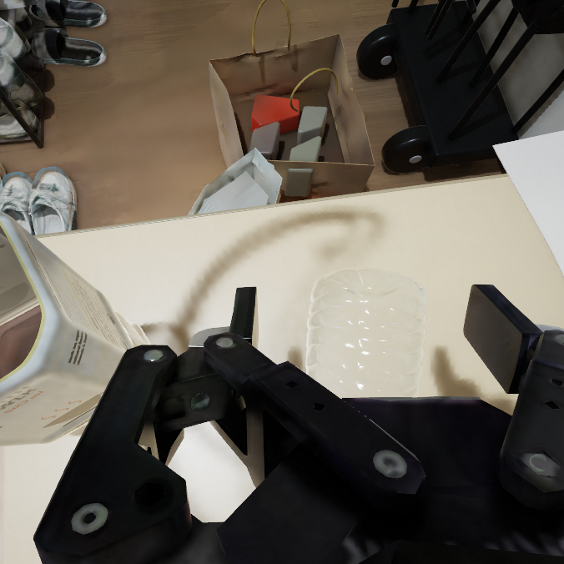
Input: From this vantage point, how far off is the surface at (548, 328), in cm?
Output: It's roughly 13.6 cm from the lens.
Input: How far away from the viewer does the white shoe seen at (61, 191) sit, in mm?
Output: Somewhere near 1077 mm.
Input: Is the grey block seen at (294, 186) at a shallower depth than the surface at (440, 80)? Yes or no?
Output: Yes.
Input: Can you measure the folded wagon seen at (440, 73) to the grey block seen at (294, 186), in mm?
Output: Looks like 515 mm.
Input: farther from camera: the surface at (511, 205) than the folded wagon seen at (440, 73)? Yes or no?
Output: No.
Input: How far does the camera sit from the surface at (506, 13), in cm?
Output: Close to 112.1 cm.
